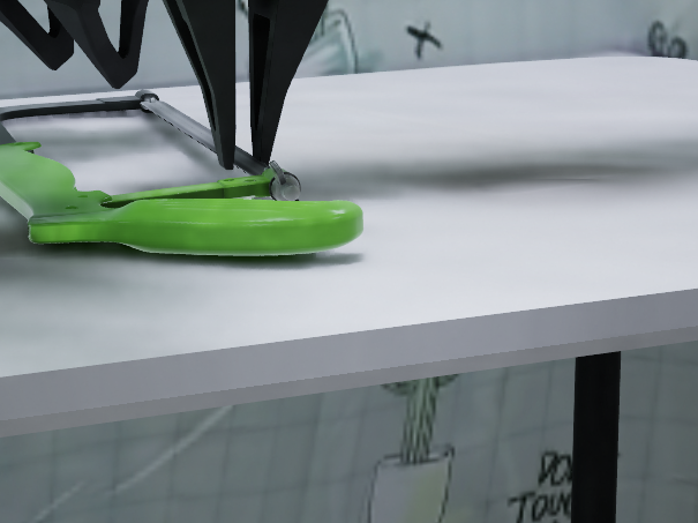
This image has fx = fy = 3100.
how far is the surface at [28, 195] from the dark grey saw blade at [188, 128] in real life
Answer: Estimated: 8.0 in.
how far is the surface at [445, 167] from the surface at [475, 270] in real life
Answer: Estimated: 9.8 in.
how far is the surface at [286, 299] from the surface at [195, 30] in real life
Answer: Estimated: 8.5 in.
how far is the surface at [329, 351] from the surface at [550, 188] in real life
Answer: Estimated: 12.4 in.
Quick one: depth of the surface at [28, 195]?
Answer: Roughly 44.8 in from the viewpoint.
